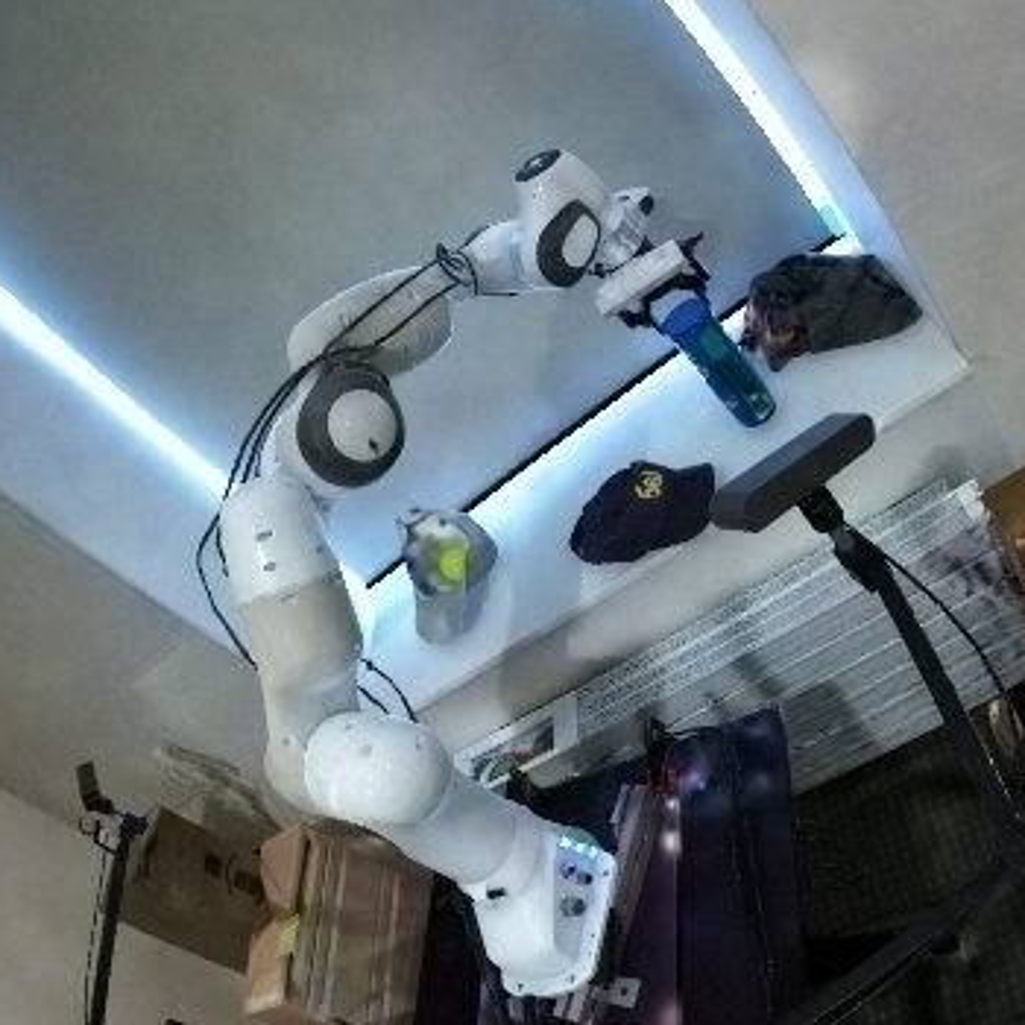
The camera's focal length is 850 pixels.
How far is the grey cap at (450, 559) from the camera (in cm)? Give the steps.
Real span: about 20.6 cm
Endpoints: (440, 507), (462, 617)
Apparent span = sqrt((462 - 440)^2 + (617 - 507)^2) = 112 px
Distance from the camera = focal length * real span / apparent span = 850 * 20.6 / 112 = 156.3 cm
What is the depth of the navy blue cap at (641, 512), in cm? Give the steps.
Real span: about 15.6 cm
Endpoints: (641, 459), (641, 558)
Apparent span = 558 - 459 = 99 px
Distance from the camera = focal length * real span / apparent span = 850 * 15.6 / 99 = 133.9 cm
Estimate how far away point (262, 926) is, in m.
1.526
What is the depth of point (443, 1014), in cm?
109.5
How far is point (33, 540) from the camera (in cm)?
123.7
